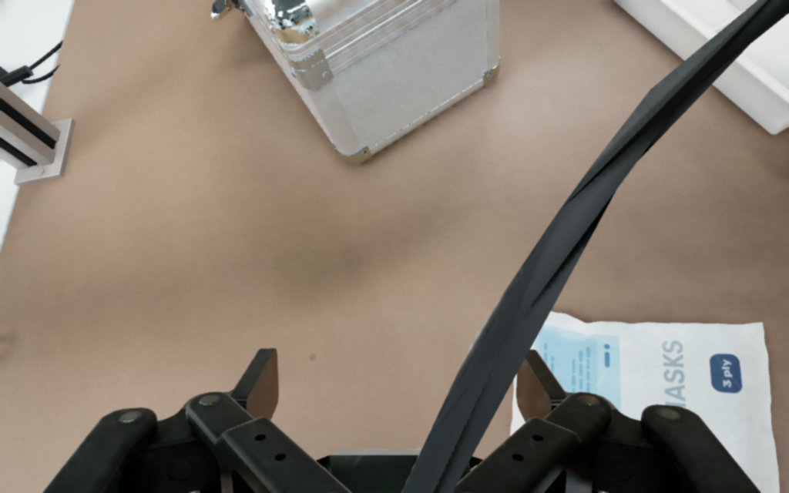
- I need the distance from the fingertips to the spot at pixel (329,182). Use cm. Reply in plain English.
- roughly 25.6 centimeters
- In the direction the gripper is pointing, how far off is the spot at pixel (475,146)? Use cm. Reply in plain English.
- Estimated 23.9 centimeters.
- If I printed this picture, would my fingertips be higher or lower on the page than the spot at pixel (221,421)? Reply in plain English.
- The fingertips are higher in the picture.
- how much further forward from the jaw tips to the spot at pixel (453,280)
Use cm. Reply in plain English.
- It's 17.5 centimeters.
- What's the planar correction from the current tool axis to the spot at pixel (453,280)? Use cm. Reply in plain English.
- It's 4.3 centimeters right and 2.4 centimeters down.
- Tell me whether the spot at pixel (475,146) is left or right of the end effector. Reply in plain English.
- For the spot at pixel (475,146), it's right.
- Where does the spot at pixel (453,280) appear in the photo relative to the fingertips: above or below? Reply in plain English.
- The spot at pixel (453,280) appears above the fingertips in the photo.
